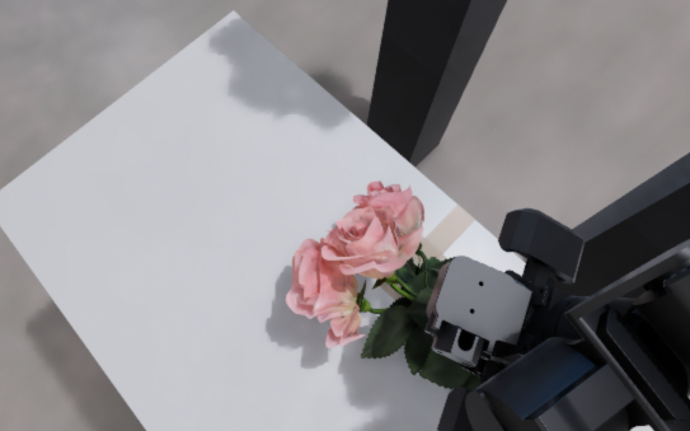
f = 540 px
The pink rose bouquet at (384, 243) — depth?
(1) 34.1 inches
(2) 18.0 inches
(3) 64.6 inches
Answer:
2
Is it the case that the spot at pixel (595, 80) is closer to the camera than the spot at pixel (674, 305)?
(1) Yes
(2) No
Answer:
2
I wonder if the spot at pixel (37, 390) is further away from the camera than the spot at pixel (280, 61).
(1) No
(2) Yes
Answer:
2
